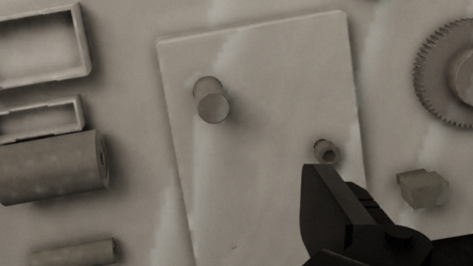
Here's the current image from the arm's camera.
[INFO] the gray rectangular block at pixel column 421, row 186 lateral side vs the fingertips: Right.
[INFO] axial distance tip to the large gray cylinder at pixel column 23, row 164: 0.130 m.
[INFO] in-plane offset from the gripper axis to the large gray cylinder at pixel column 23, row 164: 0.072 m to the left, then 0.044 m down.
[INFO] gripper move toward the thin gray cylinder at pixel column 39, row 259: 0.071 m to the left, then 0.111 m down, then 0.148 m forward.
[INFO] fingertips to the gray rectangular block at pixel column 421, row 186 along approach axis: 0.137 m.
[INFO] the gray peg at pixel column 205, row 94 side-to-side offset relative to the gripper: 0.024 m to the right.
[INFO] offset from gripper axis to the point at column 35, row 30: 0.070 m to the left, then 0.024 m up.
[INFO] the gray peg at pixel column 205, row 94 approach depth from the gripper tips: 0.112 m.
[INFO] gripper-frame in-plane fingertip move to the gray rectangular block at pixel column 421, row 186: 0.146 m to the right, then 0.060 m down.
